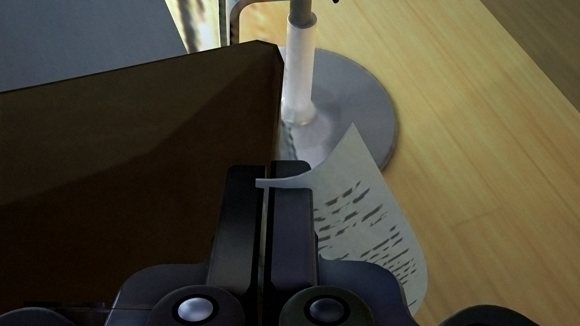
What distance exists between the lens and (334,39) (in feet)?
5.93

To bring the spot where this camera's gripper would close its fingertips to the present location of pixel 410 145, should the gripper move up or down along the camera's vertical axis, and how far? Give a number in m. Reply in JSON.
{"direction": "up", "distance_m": 0.051}

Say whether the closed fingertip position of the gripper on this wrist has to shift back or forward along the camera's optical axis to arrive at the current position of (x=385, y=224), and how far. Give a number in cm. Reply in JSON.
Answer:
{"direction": "forward", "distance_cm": 2.4}

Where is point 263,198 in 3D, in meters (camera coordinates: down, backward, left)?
(0.006, -0.110, 0.004)

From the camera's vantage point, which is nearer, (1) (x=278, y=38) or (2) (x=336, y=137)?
(2) (x=336, y=137)

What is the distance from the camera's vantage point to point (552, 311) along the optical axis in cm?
135.6

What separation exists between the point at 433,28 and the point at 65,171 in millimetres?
1807

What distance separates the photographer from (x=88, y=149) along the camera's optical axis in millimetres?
127

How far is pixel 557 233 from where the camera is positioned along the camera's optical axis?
1.46 meters

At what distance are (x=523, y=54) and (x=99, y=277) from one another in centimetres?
177.0

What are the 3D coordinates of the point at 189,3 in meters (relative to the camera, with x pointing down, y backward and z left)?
(-0.454, -1.879, 0.287)

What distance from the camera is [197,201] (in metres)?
0.17

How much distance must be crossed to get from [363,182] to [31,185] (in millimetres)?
67

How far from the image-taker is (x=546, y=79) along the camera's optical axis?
5.701 ft

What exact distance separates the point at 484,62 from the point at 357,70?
13.73 inches

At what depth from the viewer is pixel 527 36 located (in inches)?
72.07

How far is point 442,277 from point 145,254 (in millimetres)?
1278

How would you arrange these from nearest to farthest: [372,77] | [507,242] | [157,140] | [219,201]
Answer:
[157,140] → [219,201] → [507,242] → [372,77]

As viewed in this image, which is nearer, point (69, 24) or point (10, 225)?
point (10, 225)

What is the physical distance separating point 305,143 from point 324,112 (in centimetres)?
10.5

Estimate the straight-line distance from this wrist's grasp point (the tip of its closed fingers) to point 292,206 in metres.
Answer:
0.02

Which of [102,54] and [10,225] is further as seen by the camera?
[102,54]

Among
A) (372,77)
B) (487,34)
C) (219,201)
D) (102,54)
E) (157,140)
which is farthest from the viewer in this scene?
(487,34)

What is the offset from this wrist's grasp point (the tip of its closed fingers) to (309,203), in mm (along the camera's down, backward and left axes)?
(-2, 19, -7)

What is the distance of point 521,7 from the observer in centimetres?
189.9

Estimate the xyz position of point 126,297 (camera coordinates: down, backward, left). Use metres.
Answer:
(0.019, -0.091, 0.023)

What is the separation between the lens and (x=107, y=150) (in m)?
0.13
